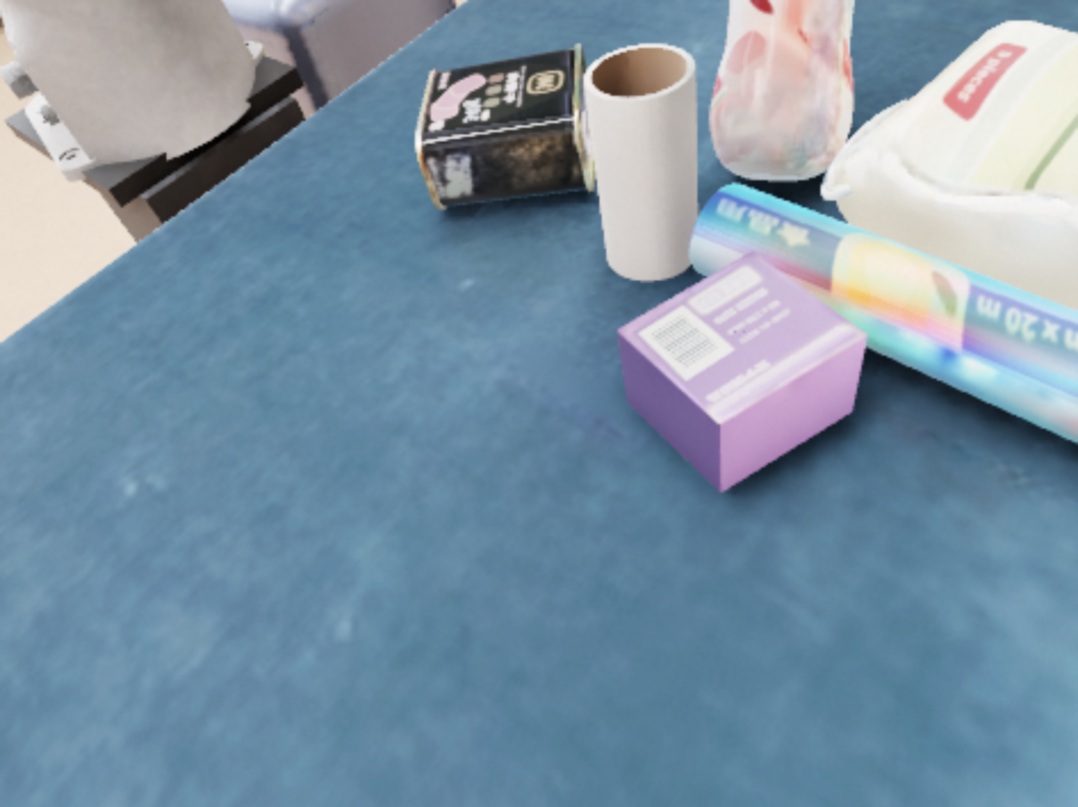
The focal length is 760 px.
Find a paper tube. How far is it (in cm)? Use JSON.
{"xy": [646, 174], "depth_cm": 34.2}
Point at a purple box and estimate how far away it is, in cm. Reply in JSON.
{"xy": [723, 370], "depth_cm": 28.9}
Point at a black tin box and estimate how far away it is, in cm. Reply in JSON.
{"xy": [472, 117], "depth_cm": 42.3}
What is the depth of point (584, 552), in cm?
30.9
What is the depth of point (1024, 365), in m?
0.277
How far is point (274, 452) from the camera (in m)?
0.375
